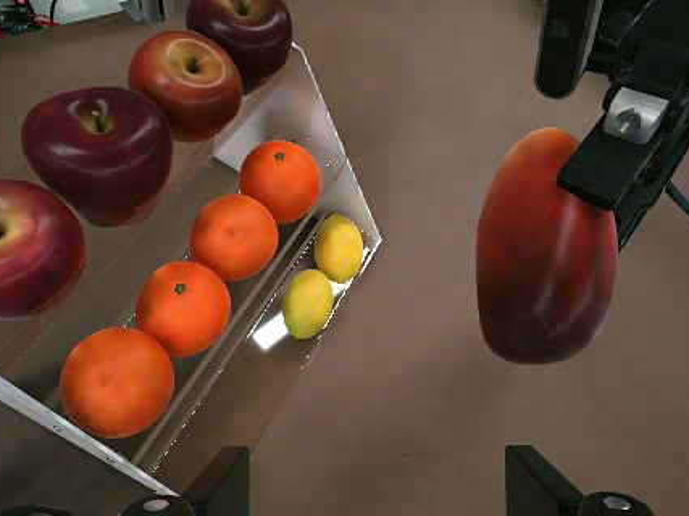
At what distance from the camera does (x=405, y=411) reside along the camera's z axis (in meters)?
0.56

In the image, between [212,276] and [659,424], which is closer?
[212,276]

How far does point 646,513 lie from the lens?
0.09 metres

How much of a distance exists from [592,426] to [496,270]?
552 mm

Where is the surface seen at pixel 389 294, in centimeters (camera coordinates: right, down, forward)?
(5.6, 4.5, 62.6)

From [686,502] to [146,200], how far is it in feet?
2.30

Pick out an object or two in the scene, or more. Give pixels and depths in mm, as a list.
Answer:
- yellow lemon [317,308]: 529 mm
- red mango [568,276]: 161 mm
- red orange apple [183,94]: 349 mm

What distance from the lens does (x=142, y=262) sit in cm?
56.1

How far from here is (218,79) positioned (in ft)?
1.19

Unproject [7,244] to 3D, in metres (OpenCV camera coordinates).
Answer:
(-0.178, -0.007, 0.274)

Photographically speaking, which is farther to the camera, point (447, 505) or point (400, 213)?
point (400, 213)

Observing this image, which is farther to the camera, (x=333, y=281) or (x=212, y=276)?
(x=333, y=281)

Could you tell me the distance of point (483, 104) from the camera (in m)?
0.84

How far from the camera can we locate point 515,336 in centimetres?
16.5

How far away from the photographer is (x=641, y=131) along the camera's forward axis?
172 millimetres

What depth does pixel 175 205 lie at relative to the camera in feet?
1.98

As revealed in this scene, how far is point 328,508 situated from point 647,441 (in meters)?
0.42

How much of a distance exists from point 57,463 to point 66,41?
516 millimetres
